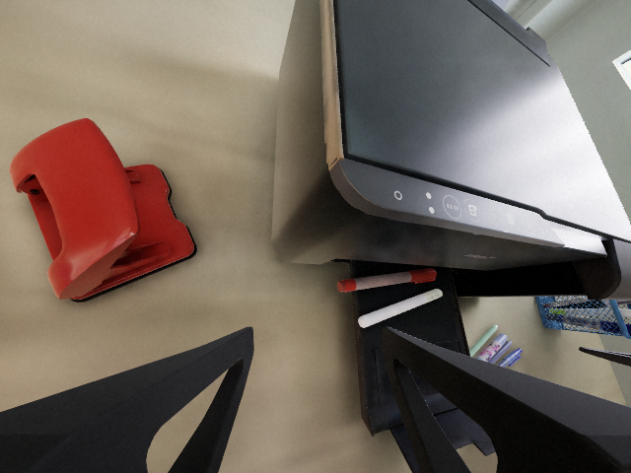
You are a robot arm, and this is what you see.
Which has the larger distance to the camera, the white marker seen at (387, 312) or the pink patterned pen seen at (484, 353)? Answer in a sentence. Seen from the camera, of the white marker seen at (387, 312) and the pink patterned pen seen at (484, 353) the further one is the pink patterned pen.
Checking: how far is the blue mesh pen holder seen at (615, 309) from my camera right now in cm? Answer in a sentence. From where the picture was taken, the blue mesh pen holder seen at (615, 309) is about 33.1 centimeters away.
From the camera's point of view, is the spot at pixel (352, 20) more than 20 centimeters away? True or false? false
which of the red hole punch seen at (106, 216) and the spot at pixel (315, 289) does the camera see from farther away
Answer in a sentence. In this photo, of the red hole punch seen at (106, 216) and the spot at pixel (315, 289), the more distant one is the spot at pixel (315, 289).
